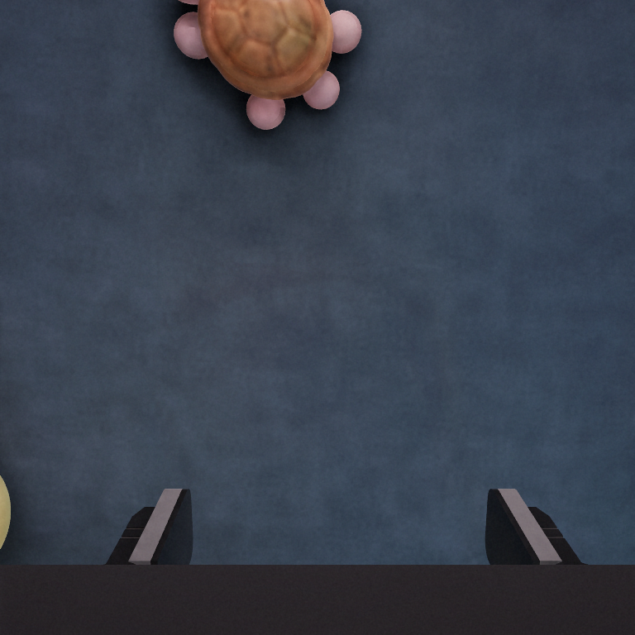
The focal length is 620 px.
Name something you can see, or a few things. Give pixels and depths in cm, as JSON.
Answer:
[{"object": "toy turtle", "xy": [257, 42], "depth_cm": 22.7}]

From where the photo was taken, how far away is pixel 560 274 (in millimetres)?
275

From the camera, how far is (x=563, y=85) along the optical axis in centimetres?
25.8

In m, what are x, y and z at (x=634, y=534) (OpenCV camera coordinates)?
(0.155, 0.106, 0.303)

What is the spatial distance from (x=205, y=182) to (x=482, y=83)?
0.403ft

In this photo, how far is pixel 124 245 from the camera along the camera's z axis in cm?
26.9

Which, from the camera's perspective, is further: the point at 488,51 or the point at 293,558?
the point at 293,558

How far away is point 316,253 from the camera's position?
271 millimetres

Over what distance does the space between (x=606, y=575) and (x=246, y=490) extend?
0.917ft

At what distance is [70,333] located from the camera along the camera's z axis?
10.93 inches

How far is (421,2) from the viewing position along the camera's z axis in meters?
0.250

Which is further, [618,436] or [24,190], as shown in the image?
[618,436]

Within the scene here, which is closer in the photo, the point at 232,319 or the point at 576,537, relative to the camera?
the point at 232,319

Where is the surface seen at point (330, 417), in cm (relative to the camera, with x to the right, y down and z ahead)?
(0.6, 4.6, 28.8)

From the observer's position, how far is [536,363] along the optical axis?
0.284m

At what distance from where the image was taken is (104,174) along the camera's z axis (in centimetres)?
26.3

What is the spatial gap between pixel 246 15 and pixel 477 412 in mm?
194

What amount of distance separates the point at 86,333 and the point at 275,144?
119 millimetres
